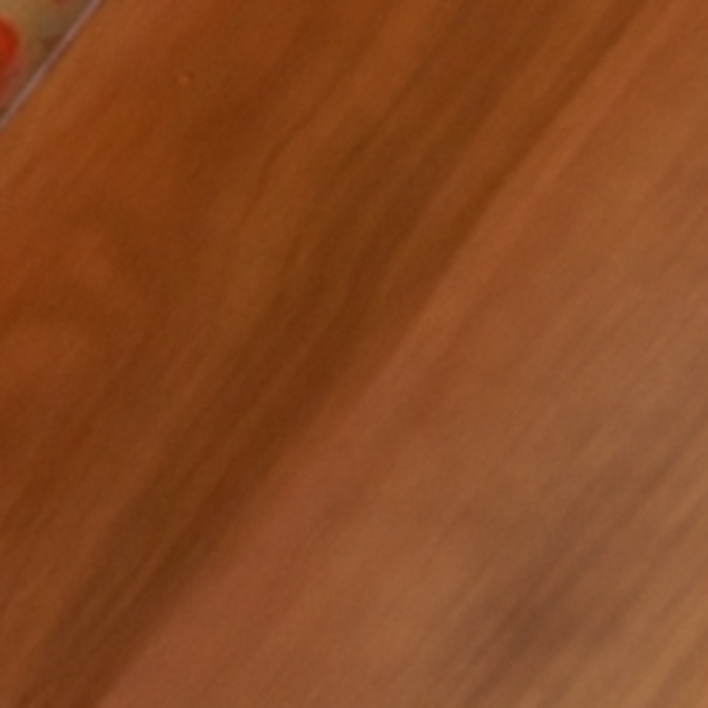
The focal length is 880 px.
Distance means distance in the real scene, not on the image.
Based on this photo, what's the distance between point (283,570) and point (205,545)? around 0.018 metres
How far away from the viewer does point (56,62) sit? around 0.190 metres
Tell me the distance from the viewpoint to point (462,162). around 0.179 metres
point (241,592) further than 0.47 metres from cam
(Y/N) N
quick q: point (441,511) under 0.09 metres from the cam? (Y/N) N
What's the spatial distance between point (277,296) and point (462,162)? around 0.048 metres
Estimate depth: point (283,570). around 0.200 metres
